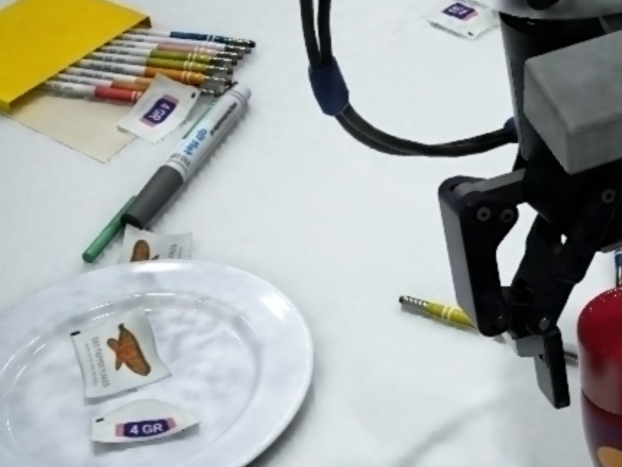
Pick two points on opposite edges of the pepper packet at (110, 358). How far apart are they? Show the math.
Real span ≈ 4.0 cm
Opposite edges: (81, 370), (154, 341)
Apparent span = √((154 - 81)² + (370 - 341)²) = 79 px
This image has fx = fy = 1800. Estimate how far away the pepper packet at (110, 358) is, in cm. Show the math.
Distance = focal length · real span / apparent span = 1800 · 4.0 / 79 = 91.1 cm
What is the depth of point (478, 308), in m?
0.689
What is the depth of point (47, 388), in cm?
91.0
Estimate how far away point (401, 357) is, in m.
0.908
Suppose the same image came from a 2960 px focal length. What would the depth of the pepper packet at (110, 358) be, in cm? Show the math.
Distance = focal length · real span / apparent span = 2960 · 4.0 / 79 = 149.9 cm
